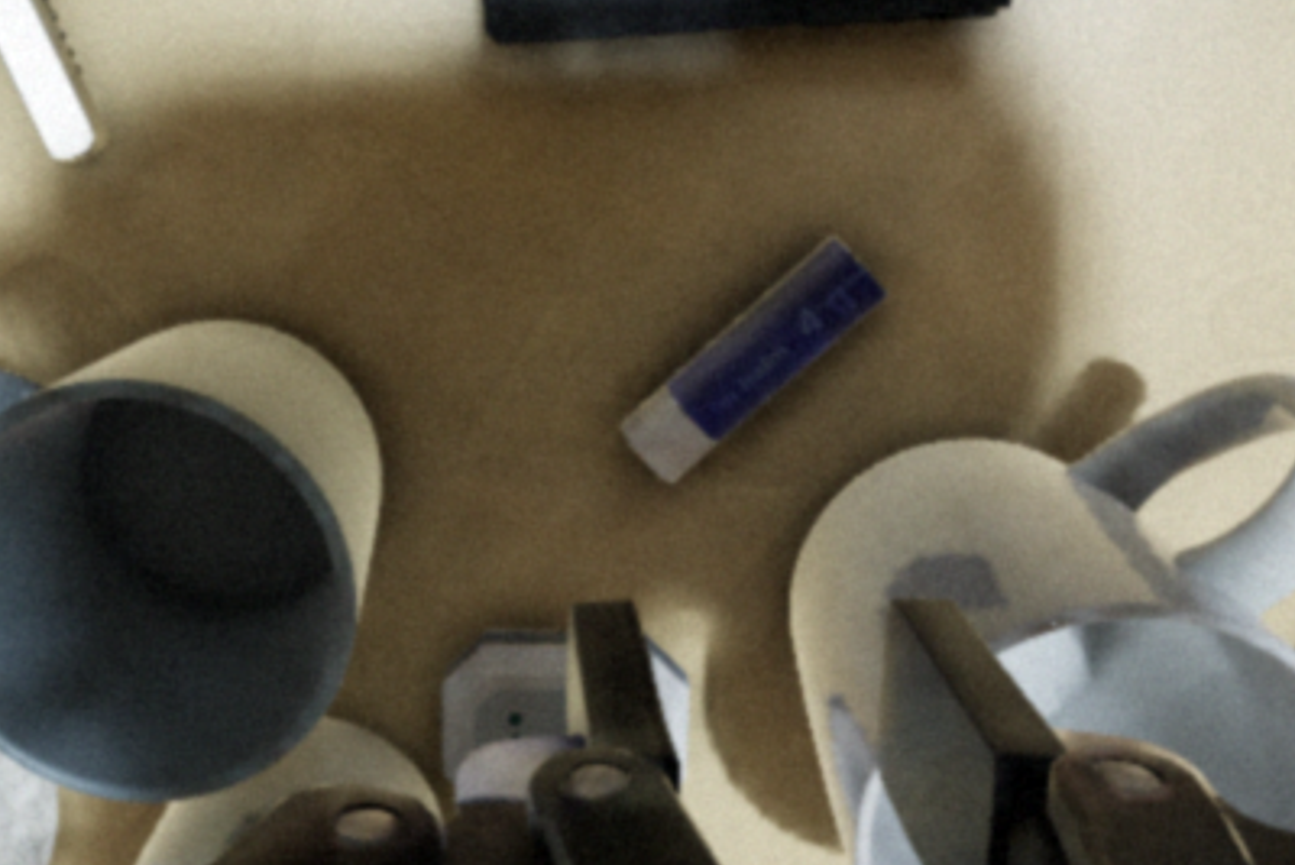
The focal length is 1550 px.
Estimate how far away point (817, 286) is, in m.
0.351
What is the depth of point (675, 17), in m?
0.340
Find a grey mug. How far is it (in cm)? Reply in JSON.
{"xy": [98, 562], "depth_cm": 38.1}
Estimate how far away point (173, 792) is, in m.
0.314
